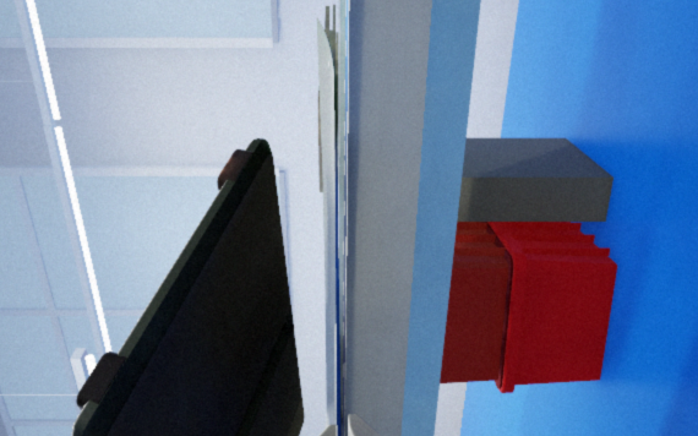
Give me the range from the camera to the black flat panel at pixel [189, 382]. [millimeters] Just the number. 310
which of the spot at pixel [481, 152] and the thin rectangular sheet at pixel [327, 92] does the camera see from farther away spot at pixel [481, 152]
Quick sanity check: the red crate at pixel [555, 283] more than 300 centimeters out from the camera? no
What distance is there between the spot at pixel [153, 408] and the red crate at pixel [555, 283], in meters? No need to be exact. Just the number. 1.59
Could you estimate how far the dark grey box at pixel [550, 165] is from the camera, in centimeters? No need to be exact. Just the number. 185
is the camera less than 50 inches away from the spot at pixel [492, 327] no
